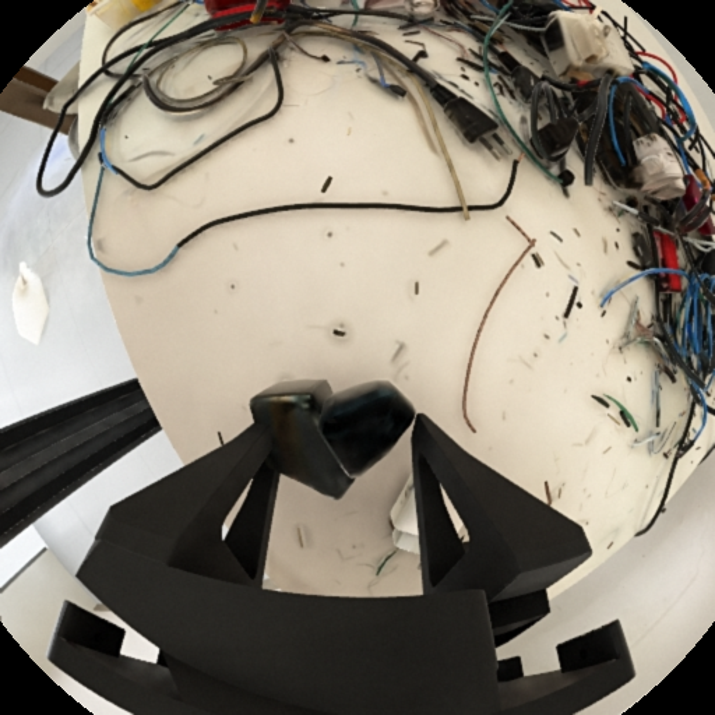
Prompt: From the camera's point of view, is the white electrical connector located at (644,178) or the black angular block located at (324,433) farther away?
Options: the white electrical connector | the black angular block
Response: the white electrical connector

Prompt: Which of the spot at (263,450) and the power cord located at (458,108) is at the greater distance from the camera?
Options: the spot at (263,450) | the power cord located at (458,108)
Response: the power cord located at (458,108)

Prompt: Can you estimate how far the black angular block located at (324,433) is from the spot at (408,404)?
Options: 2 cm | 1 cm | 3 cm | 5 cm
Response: 3 cm

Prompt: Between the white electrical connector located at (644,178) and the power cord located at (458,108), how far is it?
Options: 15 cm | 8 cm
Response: 15 cm

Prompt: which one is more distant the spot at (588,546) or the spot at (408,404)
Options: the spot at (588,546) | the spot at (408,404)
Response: the spot at (408,404)

